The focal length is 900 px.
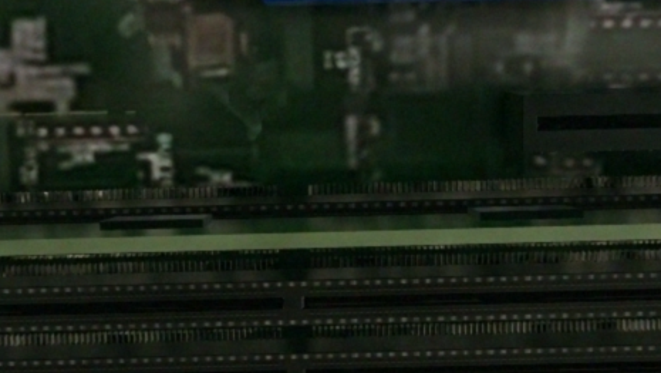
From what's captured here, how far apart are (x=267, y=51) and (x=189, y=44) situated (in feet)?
0.036

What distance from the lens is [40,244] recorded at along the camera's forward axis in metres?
0.095

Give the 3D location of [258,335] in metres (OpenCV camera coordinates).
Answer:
(-0.011, 0.022, 0.132)

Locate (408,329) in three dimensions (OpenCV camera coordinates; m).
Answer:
(0.011, 0.021, 0.131)

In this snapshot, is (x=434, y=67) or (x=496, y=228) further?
(x=434, y=67)

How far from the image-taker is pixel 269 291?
0.407ft

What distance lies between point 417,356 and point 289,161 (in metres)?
0.033

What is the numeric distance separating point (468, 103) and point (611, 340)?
0.127 ft

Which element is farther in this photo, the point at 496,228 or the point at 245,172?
the point at 245,172

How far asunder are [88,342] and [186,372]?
0.61 inches

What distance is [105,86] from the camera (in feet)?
0.414

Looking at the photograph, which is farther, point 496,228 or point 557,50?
point 557,50

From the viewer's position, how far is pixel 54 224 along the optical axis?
12.2cm

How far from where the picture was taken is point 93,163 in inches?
5.03

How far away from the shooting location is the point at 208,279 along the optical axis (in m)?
0.125

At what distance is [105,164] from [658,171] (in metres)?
0.079

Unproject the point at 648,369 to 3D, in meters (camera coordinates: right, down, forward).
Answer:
(0.045, 0.026, 0.128)

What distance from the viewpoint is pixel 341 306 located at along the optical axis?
0.410 feet

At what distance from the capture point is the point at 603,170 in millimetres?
129

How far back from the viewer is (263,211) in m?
0.122
